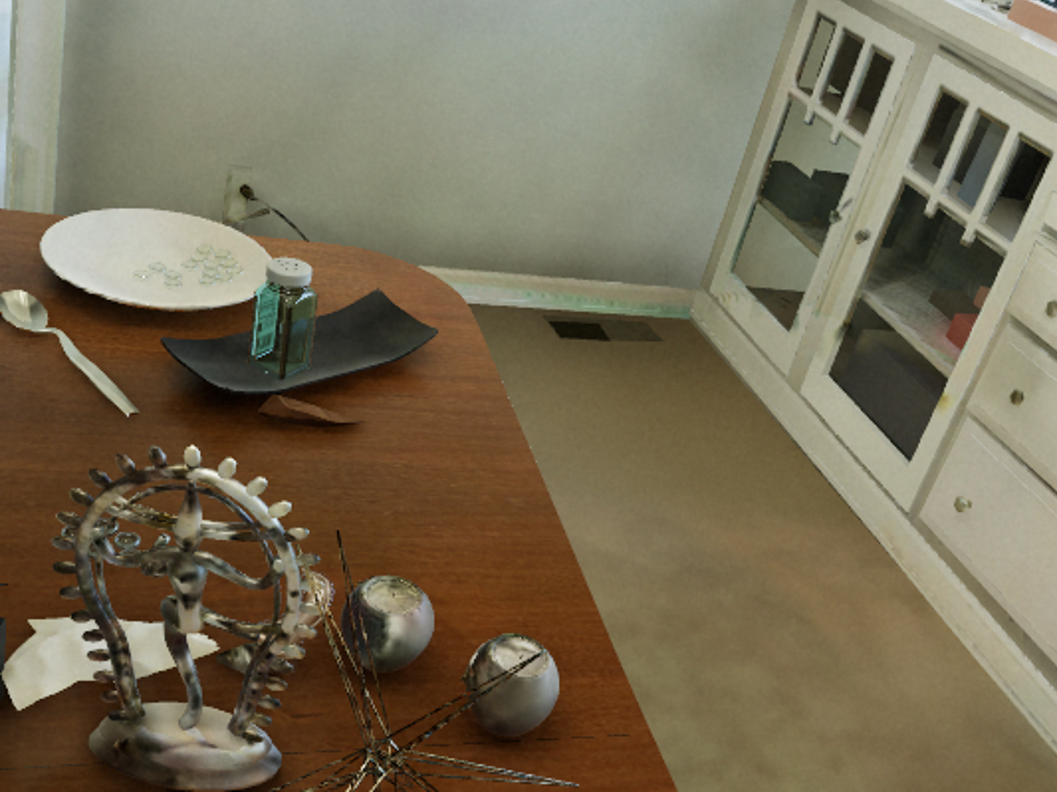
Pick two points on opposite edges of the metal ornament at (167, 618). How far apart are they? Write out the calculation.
Real span ~ 13.1 cm
Edges: (69, 618), (299, 618)
Span in pixels = 299 - 69 = 230 px
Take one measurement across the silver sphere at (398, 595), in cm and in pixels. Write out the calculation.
Real span ~ 3.5 cm
Edges: (367, 595), (418, 595)
Span in pixels = 418 - 367 = 51 px
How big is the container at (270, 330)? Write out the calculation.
Real span ~ 8.8 cm
Edges: (277, 378), (286, 286)
Span in pixels = sqrt((286 - 277)**2 + (378 - 286)**2) = 92 px
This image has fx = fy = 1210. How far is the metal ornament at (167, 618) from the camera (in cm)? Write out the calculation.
Depth = focal length * real span / span in pixels = 1210 * 13.1 / 230 = 68.9 cm
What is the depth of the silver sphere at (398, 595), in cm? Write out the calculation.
Depth = focal length * real span / span in pixels = 1210 * 3.5 / 51 = 83.0 cm
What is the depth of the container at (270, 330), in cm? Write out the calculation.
Depth = focal length * real span / span in pixels = 1210 * 8.8 / 92 = 115.7 cm
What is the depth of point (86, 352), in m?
1.086
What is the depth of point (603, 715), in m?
0.866
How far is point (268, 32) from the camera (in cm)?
266.6
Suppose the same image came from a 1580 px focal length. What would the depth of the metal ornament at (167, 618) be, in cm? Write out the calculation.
Depth = focal length * real span / span in pixels = 1580 * 13.1 / 230 = 90.0 cm
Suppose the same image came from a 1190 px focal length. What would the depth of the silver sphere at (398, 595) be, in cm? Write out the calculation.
Depth = focal length * real span / span in pixels = 1190 * 3.5 / 51 = 81.7 cm
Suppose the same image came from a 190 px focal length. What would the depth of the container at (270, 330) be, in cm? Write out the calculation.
Depth = focal length * real span / span in pixels = 190 * 8.8 / 92 = 18.2 cm
